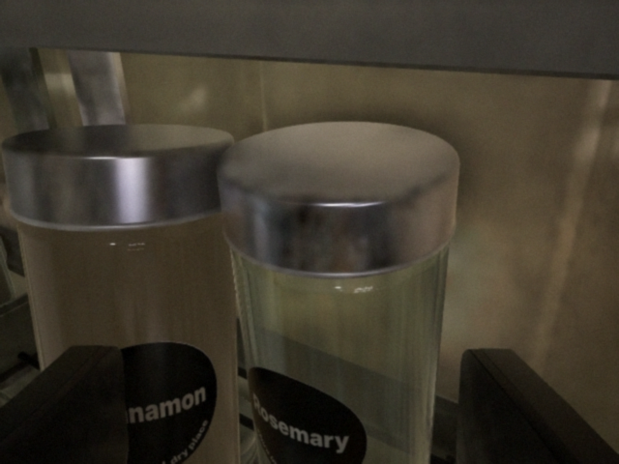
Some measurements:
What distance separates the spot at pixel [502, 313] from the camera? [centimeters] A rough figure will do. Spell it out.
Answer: thirteen centimetres
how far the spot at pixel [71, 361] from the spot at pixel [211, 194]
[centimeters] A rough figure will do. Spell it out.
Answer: four centimetres
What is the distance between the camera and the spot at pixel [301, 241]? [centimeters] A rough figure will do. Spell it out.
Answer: eight centimetres
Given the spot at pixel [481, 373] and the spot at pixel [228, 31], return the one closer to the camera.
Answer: the spot at pixel [228, 31]
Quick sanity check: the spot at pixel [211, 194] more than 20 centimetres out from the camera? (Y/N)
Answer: N
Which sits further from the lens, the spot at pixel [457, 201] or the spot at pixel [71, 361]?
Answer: the spot at pixel [457, 201]
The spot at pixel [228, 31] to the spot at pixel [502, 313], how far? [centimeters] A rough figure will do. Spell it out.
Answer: eleven centimetres
